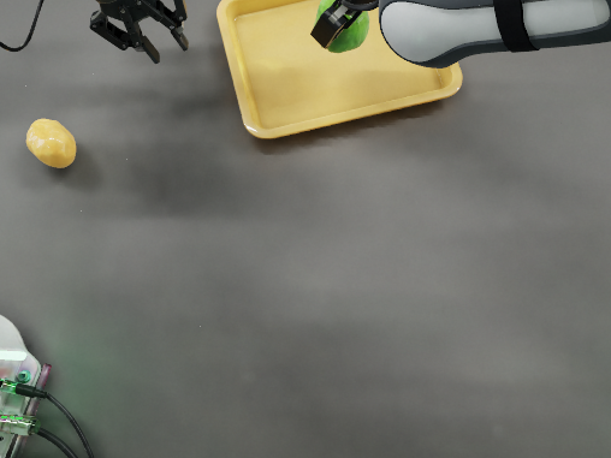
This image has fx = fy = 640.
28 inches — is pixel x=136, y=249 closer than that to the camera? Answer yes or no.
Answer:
No
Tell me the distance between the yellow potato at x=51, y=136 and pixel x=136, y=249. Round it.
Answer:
About 8 inches
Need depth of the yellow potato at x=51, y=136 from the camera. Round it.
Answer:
About 35 inches
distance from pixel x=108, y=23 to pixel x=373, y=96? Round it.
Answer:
About 16 inches
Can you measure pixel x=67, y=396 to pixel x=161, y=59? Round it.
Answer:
About 21 inches
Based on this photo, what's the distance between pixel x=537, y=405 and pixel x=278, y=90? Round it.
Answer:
About 23 inches
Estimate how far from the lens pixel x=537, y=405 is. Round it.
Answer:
About 33 inches
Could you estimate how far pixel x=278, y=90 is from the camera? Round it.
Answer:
About 39 inches
